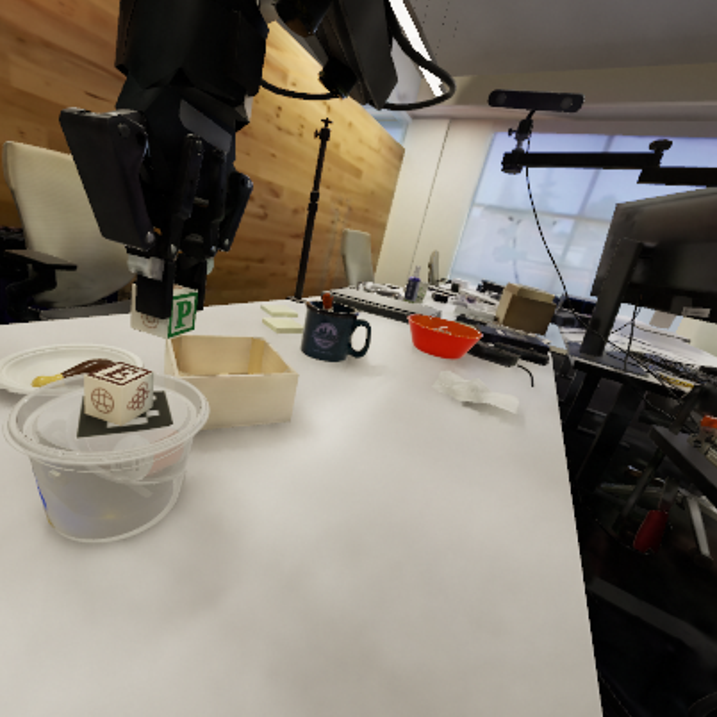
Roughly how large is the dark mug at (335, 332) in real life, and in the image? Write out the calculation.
Real size ~ 12.6 cm
Opposite edges: (303, 328), (370, 337)
Size in pixels = sqrt((370 - 303)**2 + (337 - 328)**2) = 68 px
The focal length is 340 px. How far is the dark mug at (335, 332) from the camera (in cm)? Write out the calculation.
Distance = focal length * real size / size in pixels = 340 * 12.6 / 68 = 63.0 cm
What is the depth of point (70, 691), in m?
0.158
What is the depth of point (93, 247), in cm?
141.6
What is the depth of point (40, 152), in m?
1.266
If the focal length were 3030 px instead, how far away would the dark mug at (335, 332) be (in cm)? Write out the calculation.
Distance = focal length * real size / size in pixels = 3030 * 12.6 / 68 = 561.4 cm
